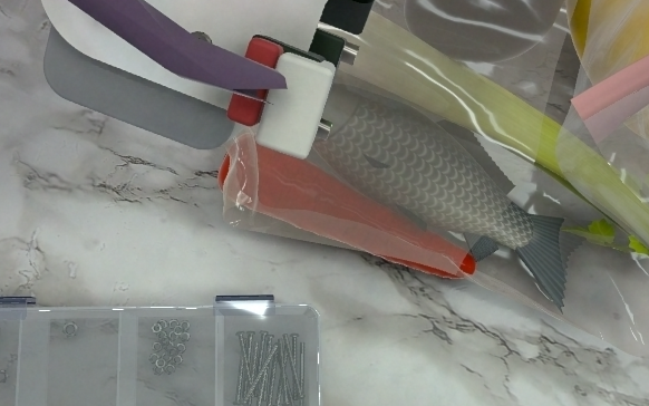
<question>At what distance from the camera does the surface at column 387, row 269 appear in mm? Answer in a sentence.</question>
<answer>The camera is 389 millimetres from the surface at column 387, row 269.</answer>
<question>Need the farther of the surface at column 219, row 142 and the grey fake fish at pixel column 510, row 230 from the camera. Answer in a sentence.</question>
<answer>The grey fake fish at pixel column 510, row 230 is farther.</answer>
<question>what is distance between the surface at column 210, row 114 and the grey fake fish at pixel column 510, row 230
[mm] Tell me briefly.</question>
<answer>Best guess: 275 millimetres.</answer>
<question>I need the actual distance from the surface at column 219, row 142 to the surface at column 387, row 269, not the on-screen one. [mm] Tell me briefly.</question>
<answer>approx 260 millimetres</answer>
<question>How far does the surface at column 125, row 45 lie from the point of view of this shot in mm? Answer in a sentence.</question>
<answer>The surface at column 125, row 45 sits about 134 millimetres away.</answer>
<question>At what distance from the camera does the surface at column 129, row 189 appear in mm? Tell me briefly.</question>
<answer>387 millimetres.</answer>
